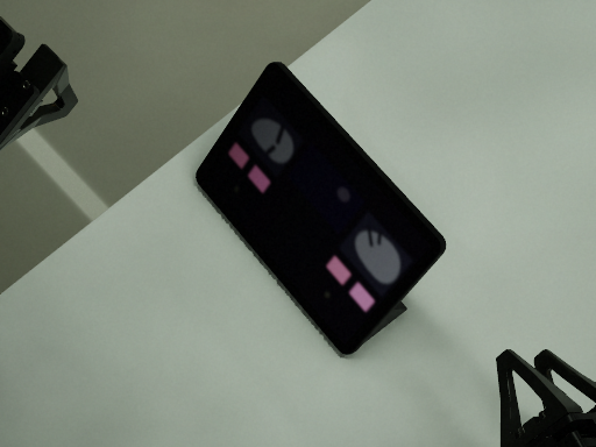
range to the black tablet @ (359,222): 91 centimeters
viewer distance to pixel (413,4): 110 centimeters
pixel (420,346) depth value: 95 centimeters
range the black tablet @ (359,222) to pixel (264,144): 12 centimeters
